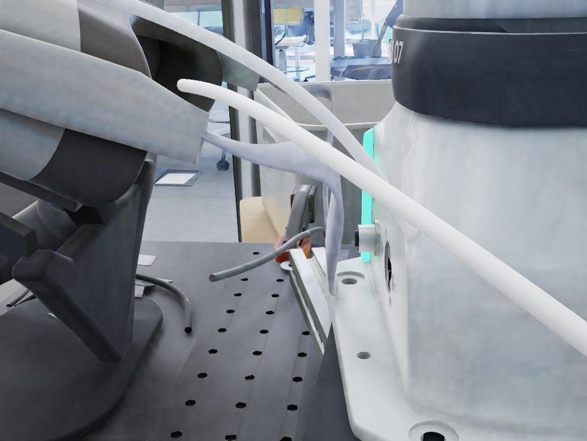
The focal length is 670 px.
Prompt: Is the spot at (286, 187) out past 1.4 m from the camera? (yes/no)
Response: No.

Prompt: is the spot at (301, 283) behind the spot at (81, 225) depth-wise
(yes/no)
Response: Yes.

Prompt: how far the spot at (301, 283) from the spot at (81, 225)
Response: Approximately 0.137 m.

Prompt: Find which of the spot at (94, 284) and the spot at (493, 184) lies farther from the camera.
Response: The spot at (94, 284).

